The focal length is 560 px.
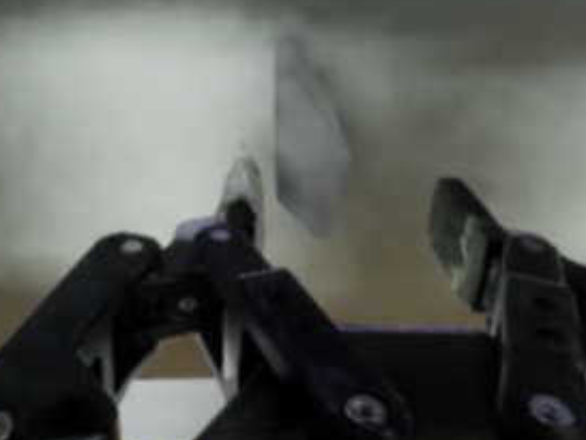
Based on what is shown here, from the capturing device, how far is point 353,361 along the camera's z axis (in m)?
0.086

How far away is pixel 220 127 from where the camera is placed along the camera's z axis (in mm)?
269

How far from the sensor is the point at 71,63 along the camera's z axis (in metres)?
0.249

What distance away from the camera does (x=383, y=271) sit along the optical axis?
0.314 meters

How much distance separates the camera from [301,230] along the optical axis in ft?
0.981

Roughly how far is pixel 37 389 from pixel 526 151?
26.3 centimetres

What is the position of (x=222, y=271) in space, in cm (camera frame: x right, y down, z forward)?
(-1.4, 0.9, 11.1)

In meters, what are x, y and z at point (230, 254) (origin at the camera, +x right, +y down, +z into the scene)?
(-0.013, 0.006, 0.117)

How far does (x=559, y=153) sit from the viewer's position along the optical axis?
288 millimetres

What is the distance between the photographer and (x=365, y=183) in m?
0.288

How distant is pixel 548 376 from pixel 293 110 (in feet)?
0.391

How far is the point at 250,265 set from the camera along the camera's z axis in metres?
0.114
